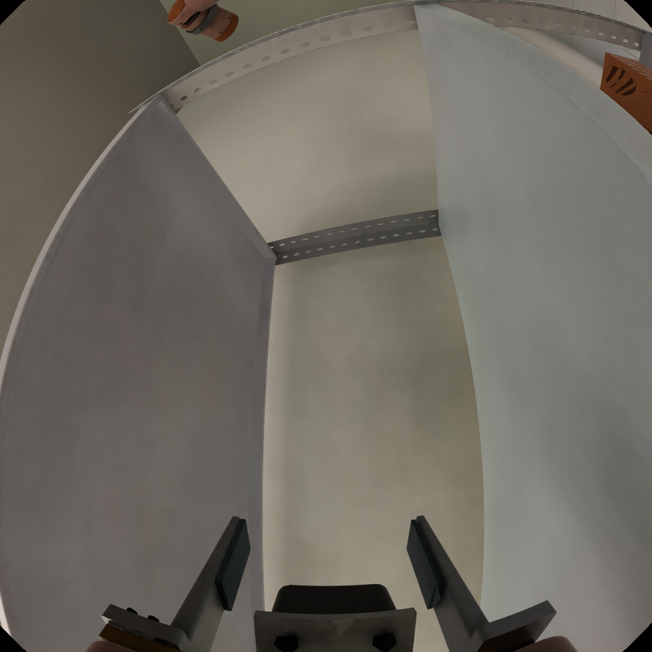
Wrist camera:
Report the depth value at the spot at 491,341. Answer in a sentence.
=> The camera is separated from the spot at 491,341 by 291 millimeters.
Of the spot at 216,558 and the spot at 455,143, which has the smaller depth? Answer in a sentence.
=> Of the spot at 216,558 and the spot at 455,143, the one in front from the camera's view is the spot at 216,558.
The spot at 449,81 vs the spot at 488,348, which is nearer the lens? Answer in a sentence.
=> Of the two, the spot at 449,81 and the spot at 488,348, the one nearest the camera is the spot at 449,81.
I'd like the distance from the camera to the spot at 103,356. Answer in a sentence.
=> Looking through the camera, the spot at 103,356 is about 237 millimeters away.
